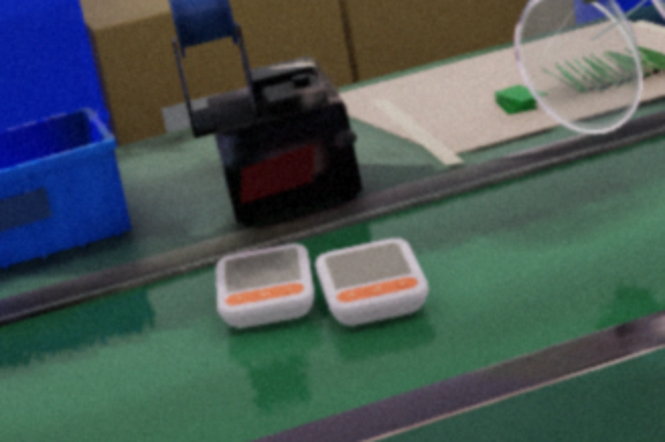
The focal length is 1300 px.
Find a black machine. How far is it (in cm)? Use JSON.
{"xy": [264, 149], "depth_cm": 111.0}
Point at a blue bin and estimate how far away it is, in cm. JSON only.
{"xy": [3, 224], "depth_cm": 113.7}
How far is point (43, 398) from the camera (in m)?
0.894
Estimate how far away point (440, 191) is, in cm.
110.4
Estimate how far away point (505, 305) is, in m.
0.888
